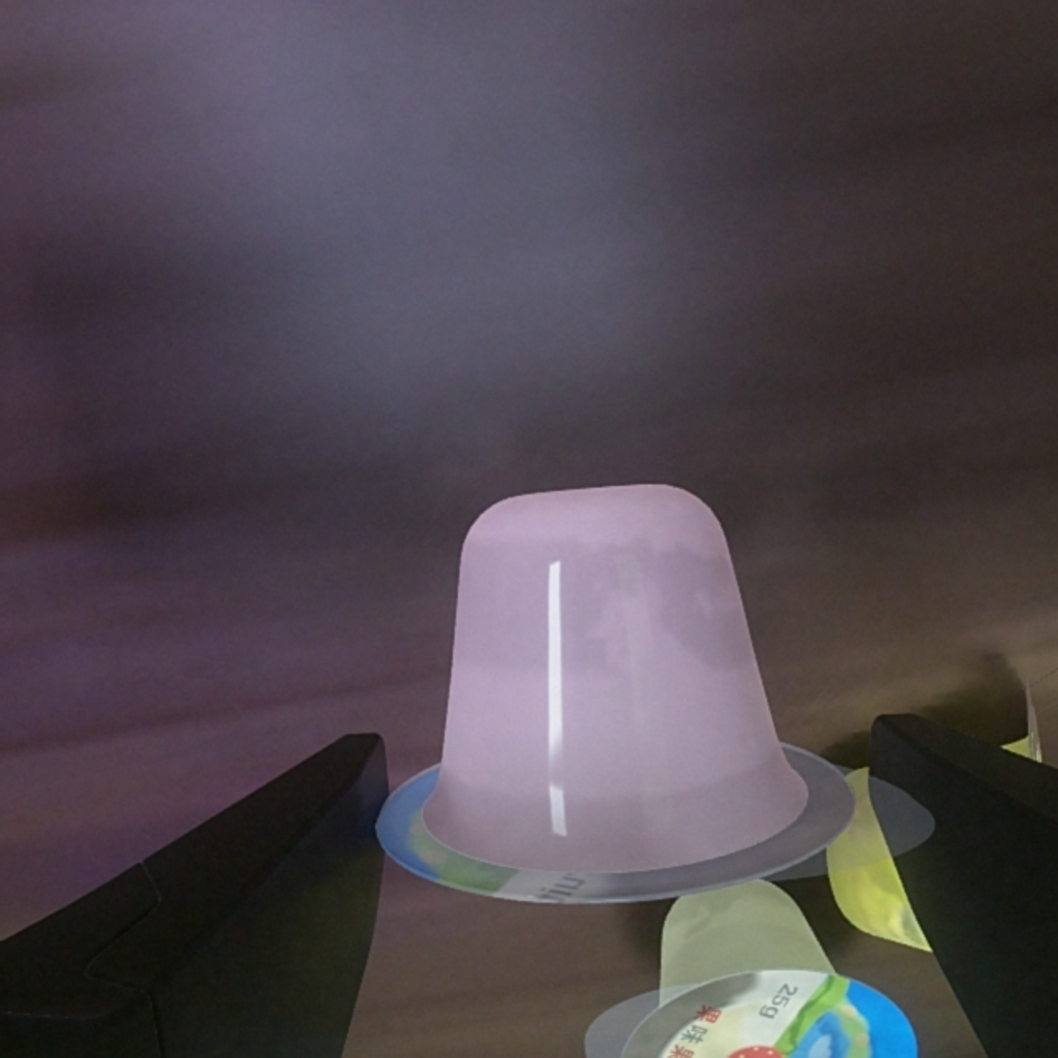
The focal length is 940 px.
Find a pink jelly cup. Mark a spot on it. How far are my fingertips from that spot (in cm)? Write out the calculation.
Where the fingertips would meet: at (623, 769), depth ≈ 10.6 cm
Pink jelly cup: at (529, 795), depth ≈ 8.5 cm
Ahead = object depth − fingertip depth = 8.5 − 10.6 = -2.1 cm
Right of the fingertips ≈ -1.1 cm
Down from the fingertips ≈ -0.3 cm
Straight-line distance = √(ahead² + right² + down²) = √((-2.1)² + (-1.1)² + (-0.3)²) = 2.4 cm
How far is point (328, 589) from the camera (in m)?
0.154
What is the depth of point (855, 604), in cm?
15.6
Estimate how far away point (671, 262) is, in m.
0.131
